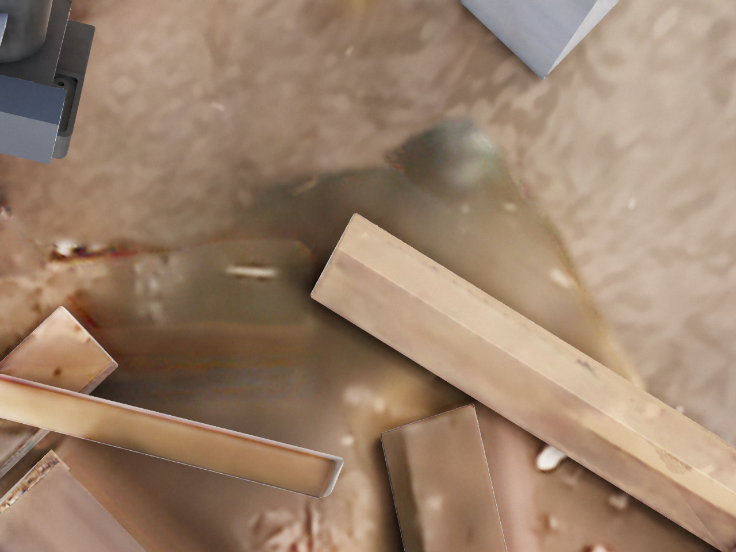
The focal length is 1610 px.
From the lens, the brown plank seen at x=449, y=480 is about 94.3cm away.
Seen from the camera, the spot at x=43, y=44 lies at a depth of 81.4cm.
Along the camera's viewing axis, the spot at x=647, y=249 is 98.5cm out.
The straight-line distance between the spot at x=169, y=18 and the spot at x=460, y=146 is 19.4cm.
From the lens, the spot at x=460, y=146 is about 98.5cm away.
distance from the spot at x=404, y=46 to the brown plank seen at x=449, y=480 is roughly 26.6cm
